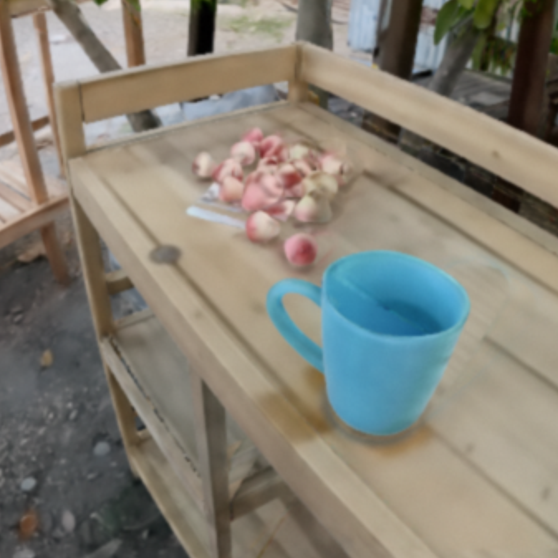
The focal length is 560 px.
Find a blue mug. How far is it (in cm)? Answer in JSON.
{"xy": [394, 340], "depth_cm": 30.1}
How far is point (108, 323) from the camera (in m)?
0.88
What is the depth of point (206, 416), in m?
0.52
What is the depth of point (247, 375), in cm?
41.3
